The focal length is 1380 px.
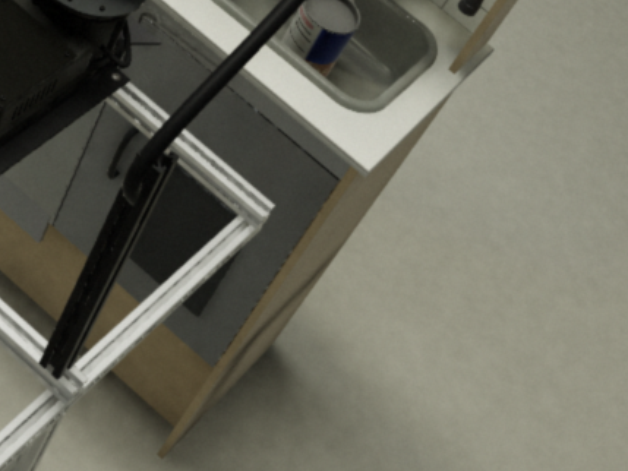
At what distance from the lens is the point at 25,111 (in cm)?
113.7

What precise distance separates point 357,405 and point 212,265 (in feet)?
3.008

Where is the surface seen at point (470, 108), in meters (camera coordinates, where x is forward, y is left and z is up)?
(2.533, -0.286, 0.231)

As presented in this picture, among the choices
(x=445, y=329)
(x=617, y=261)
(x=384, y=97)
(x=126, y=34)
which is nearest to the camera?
(x=126, y=34)

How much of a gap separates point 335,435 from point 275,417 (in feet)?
0.306

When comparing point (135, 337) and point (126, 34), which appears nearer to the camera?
point (135, 337)

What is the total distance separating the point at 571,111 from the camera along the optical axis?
2638mm

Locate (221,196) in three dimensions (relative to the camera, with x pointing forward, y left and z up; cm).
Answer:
(122.6, 8.2, 3.4)

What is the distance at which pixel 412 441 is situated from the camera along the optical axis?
2063mm

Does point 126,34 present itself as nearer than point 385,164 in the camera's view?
Yes

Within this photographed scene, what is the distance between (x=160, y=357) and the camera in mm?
1848

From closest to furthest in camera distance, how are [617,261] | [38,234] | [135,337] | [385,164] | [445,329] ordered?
[135,337]
[385,164]
[38,234]
[445,329]
[617,261]

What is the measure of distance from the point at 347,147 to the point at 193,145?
0.676 feet

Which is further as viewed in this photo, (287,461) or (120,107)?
(287,461)

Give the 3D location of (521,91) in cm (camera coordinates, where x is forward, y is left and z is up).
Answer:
(261.7, -39.1, 27.2)

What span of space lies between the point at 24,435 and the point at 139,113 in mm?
331

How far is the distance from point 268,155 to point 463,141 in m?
1.077

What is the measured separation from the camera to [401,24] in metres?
1.528

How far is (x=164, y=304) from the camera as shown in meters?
1.143

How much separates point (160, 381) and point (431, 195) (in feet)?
2.267

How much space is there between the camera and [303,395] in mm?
2033

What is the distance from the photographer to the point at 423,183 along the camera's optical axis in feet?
7.799

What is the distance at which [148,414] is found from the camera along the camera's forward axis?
6.281ft
